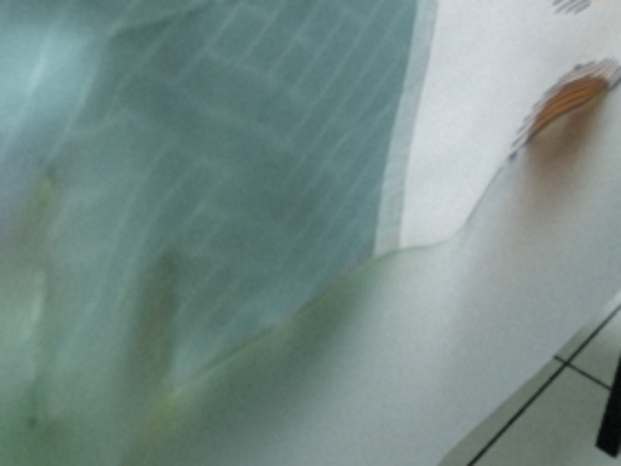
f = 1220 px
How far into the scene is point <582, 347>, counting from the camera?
roughly 1.69 m
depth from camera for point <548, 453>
roughly 1.54 m
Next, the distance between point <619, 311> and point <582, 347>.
roughly 0.10 m
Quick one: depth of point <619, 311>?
roughly 1.74 m
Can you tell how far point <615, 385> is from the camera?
roughly 1.48 m
